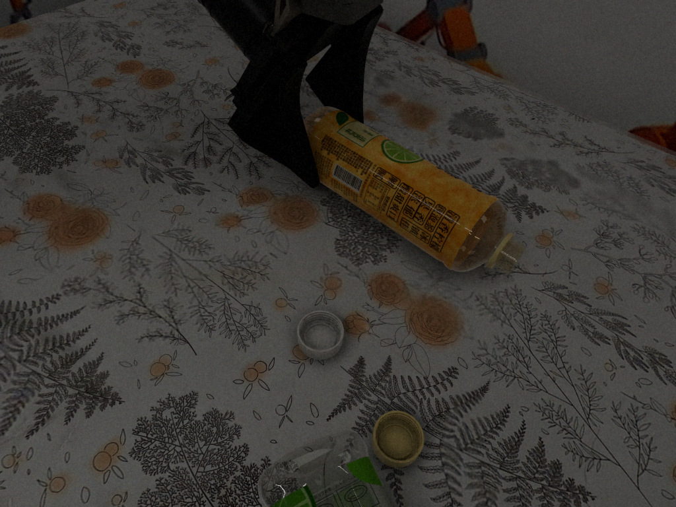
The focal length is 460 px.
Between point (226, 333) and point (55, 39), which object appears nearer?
point (226, 333)

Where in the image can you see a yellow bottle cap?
(393, 434)

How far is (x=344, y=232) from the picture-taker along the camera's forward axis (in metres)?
0.391

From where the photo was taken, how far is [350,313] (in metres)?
0.341

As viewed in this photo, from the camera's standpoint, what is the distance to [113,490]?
26.0 centimetres

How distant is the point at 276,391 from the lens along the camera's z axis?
11.86 inches

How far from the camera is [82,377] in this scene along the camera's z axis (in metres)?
0.300

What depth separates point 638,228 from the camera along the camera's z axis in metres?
0.411

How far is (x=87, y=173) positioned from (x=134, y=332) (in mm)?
183

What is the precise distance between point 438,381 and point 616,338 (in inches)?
5.59

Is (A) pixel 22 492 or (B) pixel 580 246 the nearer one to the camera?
(A) pixel 22 492

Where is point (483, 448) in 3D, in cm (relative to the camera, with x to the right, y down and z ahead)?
(9.0, 12.0, 28.5)

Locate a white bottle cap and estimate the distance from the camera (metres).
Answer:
(329, 338), 0.325 metres

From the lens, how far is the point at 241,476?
26.8cm

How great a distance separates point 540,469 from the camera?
27.9 centimetres

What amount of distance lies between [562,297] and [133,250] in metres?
0.339

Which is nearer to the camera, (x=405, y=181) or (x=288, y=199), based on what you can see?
(x=405, y=181)

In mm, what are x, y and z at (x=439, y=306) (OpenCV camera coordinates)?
(76, 40, 348)

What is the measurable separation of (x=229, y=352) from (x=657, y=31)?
0.502 meters
